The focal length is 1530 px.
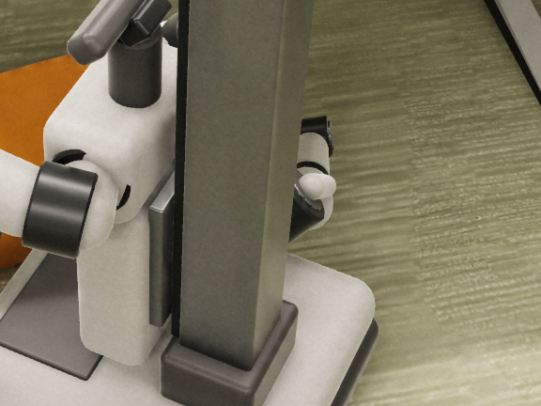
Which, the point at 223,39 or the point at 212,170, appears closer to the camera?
the point at 223,39

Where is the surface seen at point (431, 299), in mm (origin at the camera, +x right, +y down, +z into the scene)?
(246, 147, 2350)

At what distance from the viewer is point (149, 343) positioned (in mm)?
1934

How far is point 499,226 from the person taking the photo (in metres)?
2.457

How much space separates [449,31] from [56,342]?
108.8 cm

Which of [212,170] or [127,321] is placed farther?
[127,321]

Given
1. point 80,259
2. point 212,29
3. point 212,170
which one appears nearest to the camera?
point 212,29

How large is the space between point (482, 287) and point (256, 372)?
589 mm

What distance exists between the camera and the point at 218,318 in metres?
1.847

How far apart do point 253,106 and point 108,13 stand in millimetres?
178

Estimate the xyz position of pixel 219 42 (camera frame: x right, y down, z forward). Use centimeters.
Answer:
(-5.1, -16.0, 152.3)

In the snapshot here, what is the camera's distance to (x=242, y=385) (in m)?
1.887

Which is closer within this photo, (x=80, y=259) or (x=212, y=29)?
(x=212, y=29)

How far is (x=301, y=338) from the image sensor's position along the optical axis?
204.6 centimetres

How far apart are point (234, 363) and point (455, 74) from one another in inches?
38.20

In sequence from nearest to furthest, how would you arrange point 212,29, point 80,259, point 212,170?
point 212,29 → point 212,170 → point 80,259

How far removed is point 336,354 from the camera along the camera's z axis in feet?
6.705

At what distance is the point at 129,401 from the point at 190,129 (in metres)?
0.479

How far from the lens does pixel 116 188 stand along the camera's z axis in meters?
1.670

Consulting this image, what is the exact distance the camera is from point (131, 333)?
188.9cm

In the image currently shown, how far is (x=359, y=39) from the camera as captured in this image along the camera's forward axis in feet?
8.980

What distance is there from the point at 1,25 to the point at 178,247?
1046mm

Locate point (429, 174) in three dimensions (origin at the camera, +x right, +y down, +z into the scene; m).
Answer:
(0.262, -0.047, 2.525)
